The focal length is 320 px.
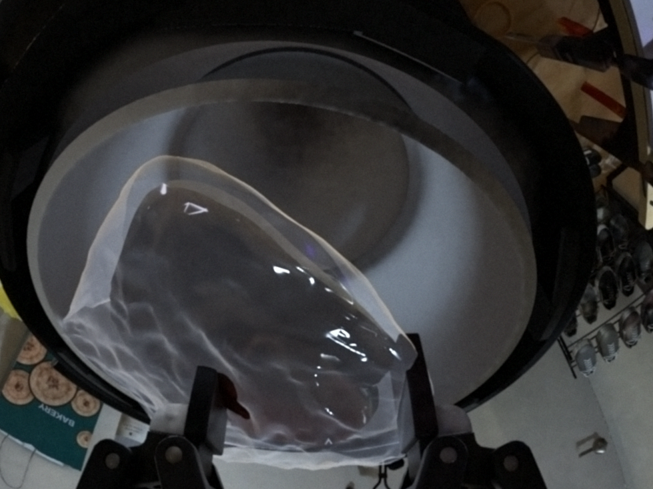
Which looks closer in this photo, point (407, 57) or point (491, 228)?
point (407, 57)

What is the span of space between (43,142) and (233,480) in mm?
987

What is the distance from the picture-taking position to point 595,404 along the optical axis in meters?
1.101

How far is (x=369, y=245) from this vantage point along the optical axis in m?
0.287

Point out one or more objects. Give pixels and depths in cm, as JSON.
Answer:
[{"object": "shoe", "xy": [649, 322], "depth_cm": 78.8}, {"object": "green paper gift bag", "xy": [60, 436], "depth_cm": 39.2}, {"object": "clear plastic bag", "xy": [229, 262], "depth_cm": 7.6}]

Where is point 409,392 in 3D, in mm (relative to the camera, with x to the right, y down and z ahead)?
(25, 44, 87)

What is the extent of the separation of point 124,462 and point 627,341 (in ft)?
4.950

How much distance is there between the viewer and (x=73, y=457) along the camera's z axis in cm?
39.9

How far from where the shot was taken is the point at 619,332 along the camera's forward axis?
91.0 cm

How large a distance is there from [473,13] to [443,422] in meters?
1.154

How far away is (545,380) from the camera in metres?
1.398

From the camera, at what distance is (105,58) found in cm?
6.4

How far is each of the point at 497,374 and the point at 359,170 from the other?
0.172 metres

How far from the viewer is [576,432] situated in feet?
3.568

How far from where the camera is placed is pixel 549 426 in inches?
48.00

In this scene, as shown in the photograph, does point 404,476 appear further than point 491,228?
No

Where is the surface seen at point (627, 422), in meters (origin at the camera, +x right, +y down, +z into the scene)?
(1.507, 0.866, 0.907)

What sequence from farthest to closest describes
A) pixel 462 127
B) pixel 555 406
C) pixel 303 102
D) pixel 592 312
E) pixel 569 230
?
pixel 555 406 > pixel 592 312 > pixel 462 127 > pixel 569 230 > pixel 303 102
